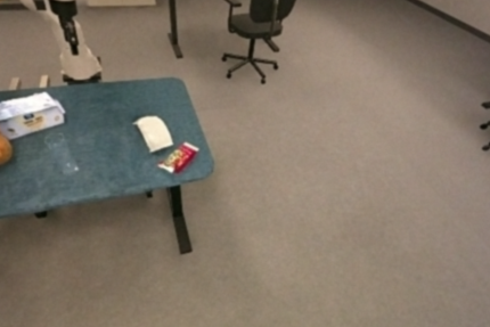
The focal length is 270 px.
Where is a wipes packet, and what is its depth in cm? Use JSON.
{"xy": [7, 113], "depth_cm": 98.4}
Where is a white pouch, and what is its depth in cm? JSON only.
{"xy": [156, 136], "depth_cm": 104.5}
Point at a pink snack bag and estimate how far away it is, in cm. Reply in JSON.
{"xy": [186, 149], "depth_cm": 101.0}
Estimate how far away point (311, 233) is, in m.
1.744
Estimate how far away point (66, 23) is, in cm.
84.7
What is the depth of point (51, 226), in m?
1.631
